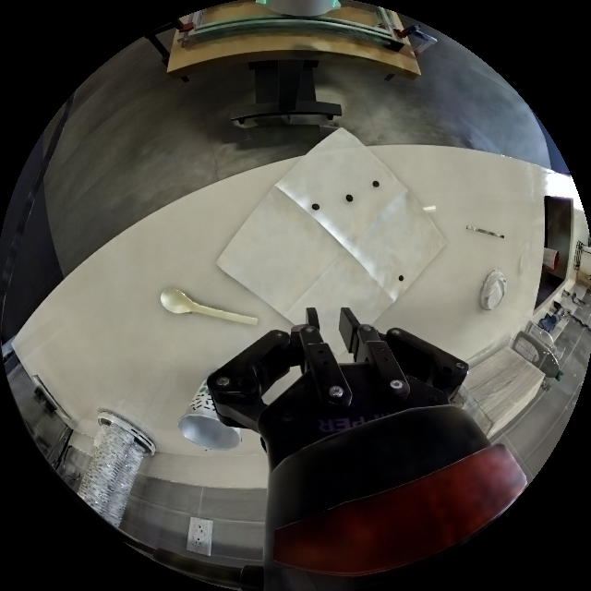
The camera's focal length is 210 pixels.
Of the spoon located at column 182, row 303 and pixel column 320, row 111, the one in front from the camera's view is the spoon located at column 182, row 303.
Measured in 3D, the distance from the spoon located at column 182, row 303 to pixel column 315, row 211 is 220 millimeters.
Seen from the camera, of the white paper towel located at column 349, row 258 and pixel column 73, row 225 the further one is pixel column 73, row 225.
Measured point to point, pixel column 252, row 521 and the white paper towel located at column 349, row 258 are 597 millimeters apart.
Looking through the camera, pixel column 353, row 104 is about 797 millimeters away.
The distance between the lens and pixel column 315, row 211 is 237 millimeters.
Measured in 3D, the distance from pixel column 353, row 104 to pixel column 394, row 285 is 1209 millimeters.
The distance between the lens and pixel column 252, row 521 is 266 millimeters.
